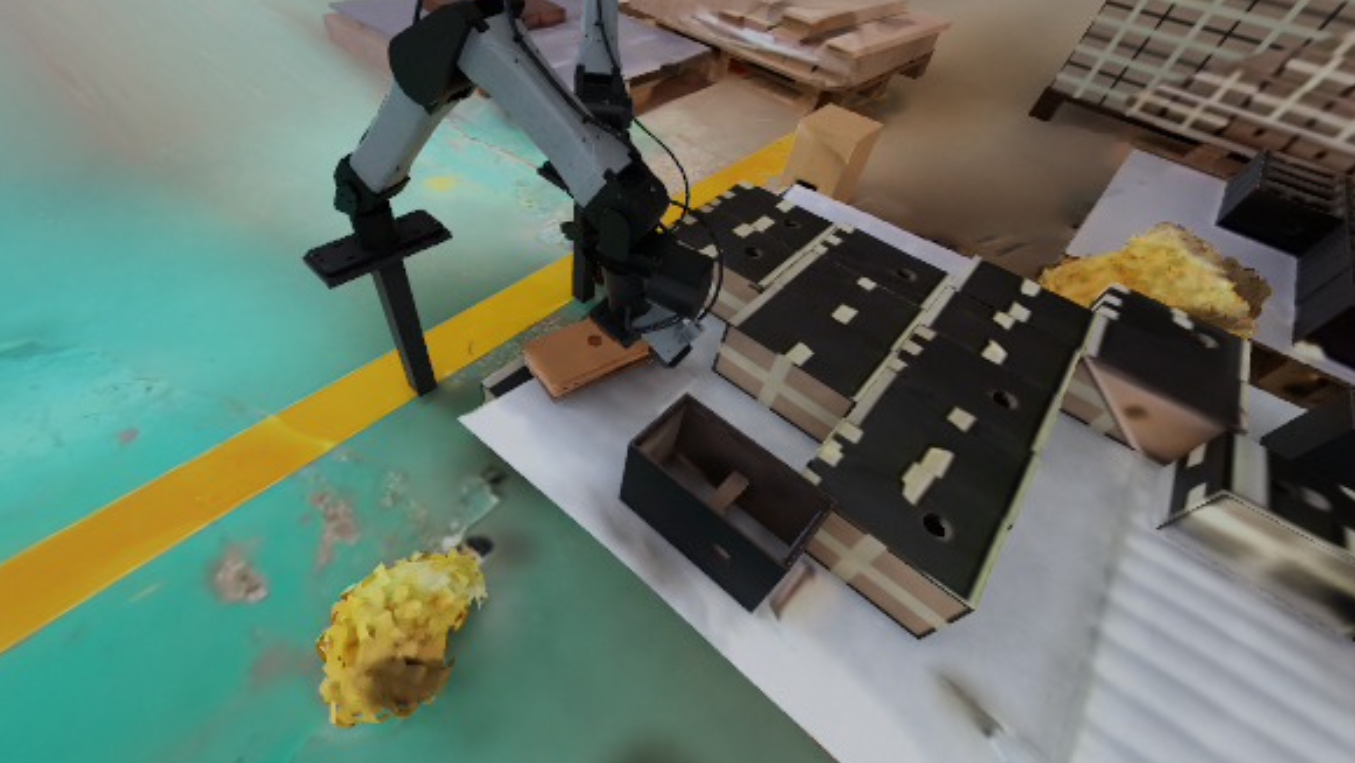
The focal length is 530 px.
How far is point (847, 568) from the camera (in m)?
0.640
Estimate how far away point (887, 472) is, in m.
0.639
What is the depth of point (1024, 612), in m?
0.659
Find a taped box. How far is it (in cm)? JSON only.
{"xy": [763, 353], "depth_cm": 77.6}
